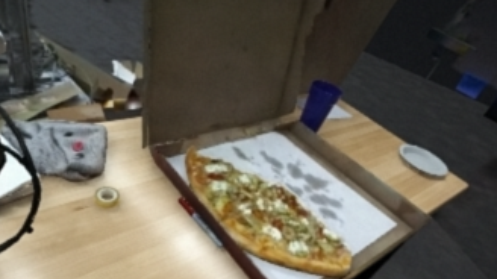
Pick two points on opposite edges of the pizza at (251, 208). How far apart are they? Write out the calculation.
True span ≈ 40.3 cm
Edges: (186, 156), (338, 277)
Apparent span = √((338 − 186)² + (277 − 156)²) = 194 px
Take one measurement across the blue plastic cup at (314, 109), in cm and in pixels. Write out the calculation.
True span ≈ 14.1 cm
Edges: (305, 125), (330, 83)
Apparent span = √((330 − 305)² + (125 − 83)²) = 49 px
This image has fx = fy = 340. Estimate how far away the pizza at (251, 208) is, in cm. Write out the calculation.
Distance from the camera = focal length × true span / apparent span = 340 × 40.3 / 194 = 70.6 cm
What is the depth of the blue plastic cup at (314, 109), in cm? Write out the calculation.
Distance from the camera = focal length × true span / apparent span = 340 × 14.1 / 49 = 97.8 cm
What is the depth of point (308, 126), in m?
1.01
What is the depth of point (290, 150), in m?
0.94
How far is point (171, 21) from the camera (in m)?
0.67
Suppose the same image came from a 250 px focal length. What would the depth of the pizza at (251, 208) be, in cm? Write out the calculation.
Distance from the camera = focal length × true span / apparent span = 250 × 40.3 / 194 = 51.9 cm
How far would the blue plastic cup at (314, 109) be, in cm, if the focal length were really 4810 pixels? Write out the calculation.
Distance from the camera = focal length × true span / apparent span = 4810 × 14.1 / 49 = 1384.1 cm
